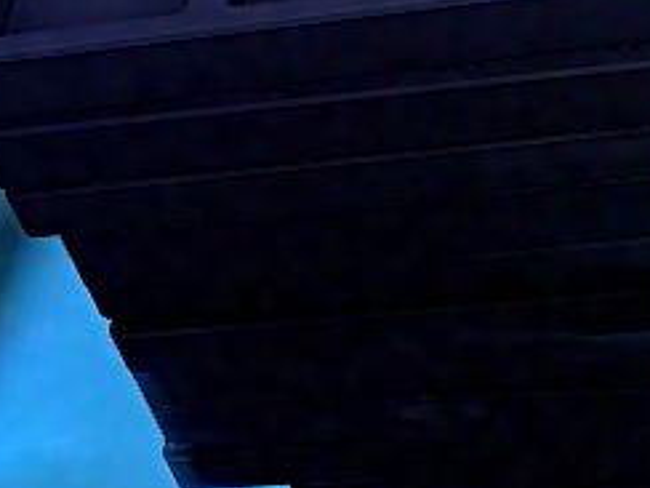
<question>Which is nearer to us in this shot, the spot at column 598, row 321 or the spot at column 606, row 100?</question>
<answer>Closer: the spot at column 606, row 100</answer>
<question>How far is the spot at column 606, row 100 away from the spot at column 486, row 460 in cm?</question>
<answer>Roughly 18.3 centimeters in a straight line.</answer>
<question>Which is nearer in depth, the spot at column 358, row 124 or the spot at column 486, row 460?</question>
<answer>The spot at column 358, row 124 is nearer.</answer>
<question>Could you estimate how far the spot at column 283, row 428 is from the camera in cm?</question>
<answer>Roughly 59.9 centimeters.</answer>
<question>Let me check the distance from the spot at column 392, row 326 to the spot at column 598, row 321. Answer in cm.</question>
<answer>6.8 centimeters</answer>
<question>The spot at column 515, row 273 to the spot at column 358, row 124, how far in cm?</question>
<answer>I'd say 8.3 centimeters.</answer>
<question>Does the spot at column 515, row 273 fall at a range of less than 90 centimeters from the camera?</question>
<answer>yes</answer>
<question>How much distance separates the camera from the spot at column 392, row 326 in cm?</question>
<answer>The spot at column 392, row 326 sits about 54.2 centimeters away.</answer>
